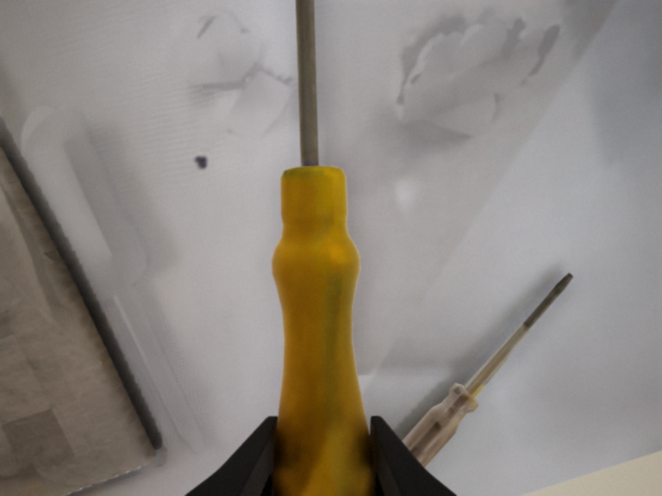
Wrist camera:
Between the spot at pixel 180,269 and the large yellow screwdriver at pixel 334,463, the lens is nearest to the large yellow screwdriver at pixel 334,463.
The estimated distance from the large yellow screwdriver at pixel 334,463 to the clear voltage tester at pixel 443,417 is 6.1 centimeters.
The image puts the clear voltage tester at pixel 443,417 at a depth of 14.1 centimeters.
From the look of it, the spot at pixel 256,1 is 12.6 centimeters from the camera.
